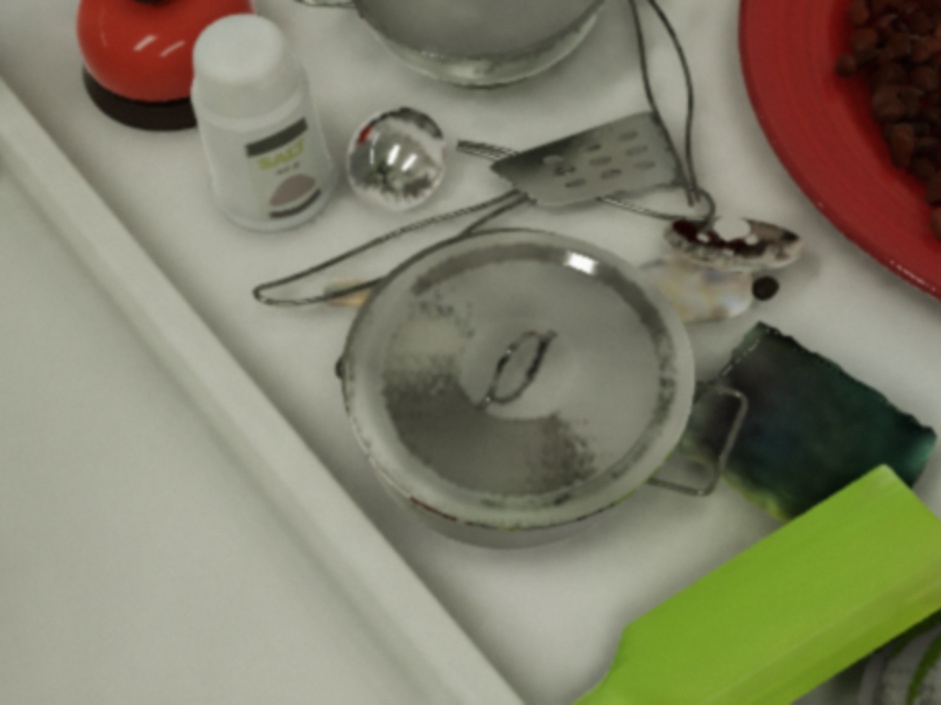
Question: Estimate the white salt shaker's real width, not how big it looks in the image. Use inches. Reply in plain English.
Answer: The width of the white salt shaker is 1.5 in.

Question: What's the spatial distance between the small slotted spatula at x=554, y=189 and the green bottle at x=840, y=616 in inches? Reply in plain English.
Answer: The small slotted spatula at x=554, y=189 and the green bottle at x=840, y=616 sit about 7.3 in from each other.

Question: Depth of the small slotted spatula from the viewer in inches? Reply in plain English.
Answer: Measured from the camera, the small slotted spatula is 19.4 in away.

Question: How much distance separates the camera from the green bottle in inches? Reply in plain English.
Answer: The green bottle has a depth from the camera of 14.6 in.

